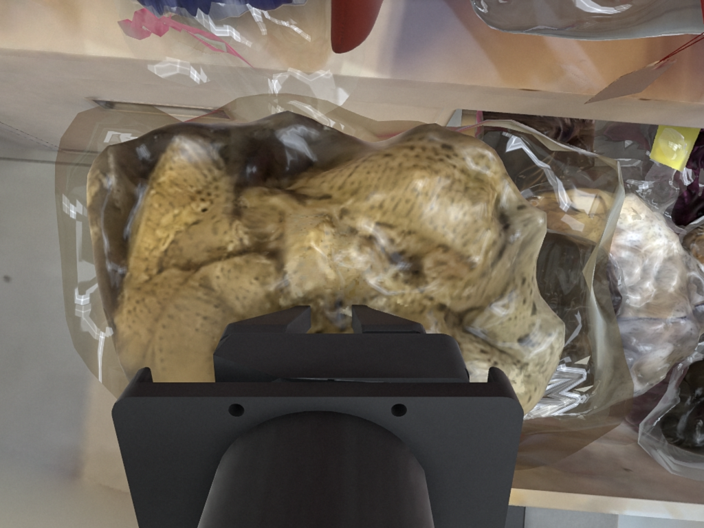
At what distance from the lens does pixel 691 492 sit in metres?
0.512

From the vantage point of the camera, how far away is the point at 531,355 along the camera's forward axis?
0.227 meters

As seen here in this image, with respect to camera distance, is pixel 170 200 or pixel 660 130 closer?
pixel 170 200

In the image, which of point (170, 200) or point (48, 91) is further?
point (48, 91)

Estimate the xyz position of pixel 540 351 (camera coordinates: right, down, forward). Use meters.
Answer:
(0.088, 0.041, 0.227)

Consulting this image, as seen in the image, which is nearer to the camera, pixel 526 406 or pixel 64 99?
pixel 526 406

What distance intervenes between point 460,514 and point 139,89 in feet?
1.669

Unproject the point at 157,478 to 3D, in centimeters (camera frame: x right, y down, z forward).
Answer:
(-5.1, 5.7, 12.9)

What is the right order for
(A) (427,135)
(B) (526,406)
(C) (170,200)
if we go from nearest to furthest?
(A) (427,135) < (C) (170,200) < (B) (526,406)

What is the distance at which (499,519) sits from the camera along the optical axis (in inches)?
5.30

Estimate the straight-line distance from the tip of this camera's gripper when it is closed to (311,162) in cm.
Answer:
7.2

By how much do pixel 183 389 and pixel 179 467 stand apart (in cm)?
2.3

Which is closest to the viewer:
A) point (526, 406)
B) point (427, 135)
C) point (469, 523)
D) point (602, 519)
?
point (469, 523)

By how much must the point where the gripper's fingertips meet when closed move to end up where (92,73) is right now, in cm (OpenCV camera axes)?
(-24.0, -20.5, 24.3)

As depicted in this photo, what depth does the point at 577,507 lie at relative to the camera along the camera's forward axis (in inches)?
19.20

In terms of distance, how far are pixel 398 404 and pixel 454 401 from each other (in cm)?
1.5

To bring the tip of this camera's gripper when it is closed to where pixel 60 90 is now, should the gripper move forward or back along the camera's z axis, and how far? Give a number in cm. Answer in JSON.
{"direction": "forward", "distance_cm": 30.2}

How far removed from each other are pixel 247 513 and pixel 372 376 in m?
0.045

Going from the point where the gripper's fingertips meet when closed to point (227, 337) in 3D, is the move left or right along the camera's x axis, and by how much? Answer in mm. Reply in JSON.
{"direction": "left", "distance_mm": 28}

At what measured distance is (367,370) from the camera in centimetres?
13.0

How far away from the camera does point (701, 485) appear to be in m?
0.535

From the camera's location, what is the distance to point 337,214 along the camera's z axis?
0.195 meters

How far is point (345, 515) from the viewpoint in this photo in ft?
0.308

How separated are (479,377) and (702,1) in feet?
0.866

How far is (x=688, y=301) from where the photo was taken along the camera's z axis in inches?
23.05

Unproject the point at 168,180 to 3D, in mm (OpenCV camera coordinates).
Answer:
(-82, -37, 218)

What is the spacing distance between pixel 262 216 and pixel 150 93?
0.388 m
